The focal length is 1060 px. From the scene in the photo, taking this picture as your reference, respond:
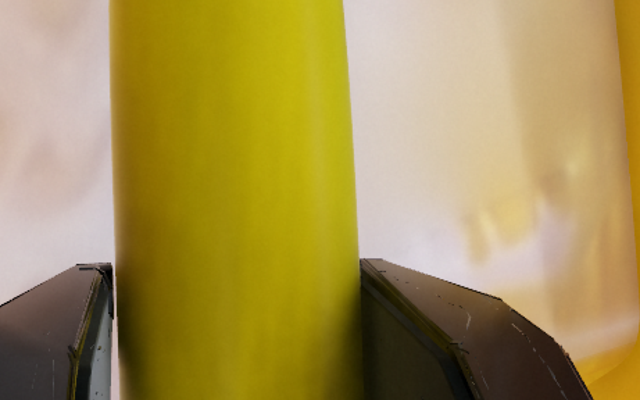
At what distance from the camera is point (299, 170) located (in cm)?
8.8

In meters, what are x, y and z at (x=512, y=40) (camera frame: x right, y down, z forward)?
(0.030, -0.025, 0.167)

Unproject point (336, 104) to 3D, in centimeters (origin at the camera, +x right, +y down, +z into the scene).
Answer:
(0.1, -0.8, 9.1)

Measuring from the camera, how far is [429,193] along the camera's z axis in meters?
0.160

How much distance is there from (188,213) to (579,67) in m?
0.106

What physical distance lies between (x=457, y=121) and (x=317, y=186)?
0.077m

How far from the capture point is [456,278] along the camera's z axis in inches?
6.51

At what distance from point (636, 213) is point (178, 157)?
0.388 feet

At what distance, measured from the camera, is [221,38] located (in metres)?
0.086

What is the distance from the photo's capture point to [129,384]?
93 millimetres

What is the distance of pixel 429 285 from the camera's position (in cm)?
9.0

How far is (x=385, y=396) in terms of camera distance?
88 millimetres

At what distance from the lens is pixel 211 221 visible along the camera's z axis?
8.6cm

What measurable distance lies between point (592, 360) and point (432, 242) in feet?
0.141

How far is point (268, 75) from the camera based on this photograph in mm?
86

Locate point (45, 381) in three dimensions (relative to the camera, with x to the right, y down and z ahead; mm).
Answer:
(-17, 11, 66)
